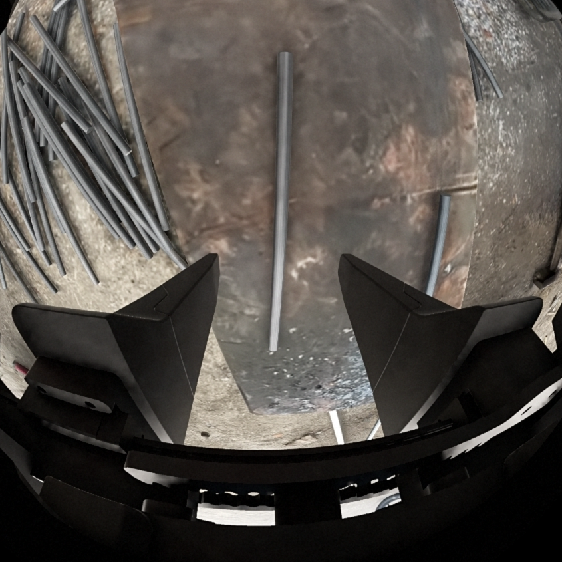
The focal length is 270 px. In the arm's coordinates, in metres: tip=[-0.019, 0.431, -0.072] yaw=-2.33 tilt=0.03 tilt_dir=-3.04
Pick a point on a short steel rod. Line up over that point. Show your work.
Short steel rod: pixel (77, 139)
Spot straight below the gripper: (278, 254)
Gap right in the picture ≈ -0.127 m
Gap up in the picture ≈ 0.058 m
Picture right, in the arm's axes = (cos(yaw), sin(yaw)) = (cos(-2.33), sin(-2.33)) = (-0.688, -0.725)
Picture up, in the arm's axes = (-sin(yaw), cos(yaw)) = (0.725, -0.688)
Move = gap right × picture right + gap up × picture up = -0.127 × (-0.688, -0.725) + 0.058 × (0.725, -0.688) = (0.129, 0.052) m
Target = tip + move = (-0.019, 0.431) + (0.129, 0.052) = (0.110, 0.483) m
Length of the move = √(0.129² + 0.052²) = 0.139 m
Lined up already (within 0.02 m)? 0.139 ≥ 0.02, so no
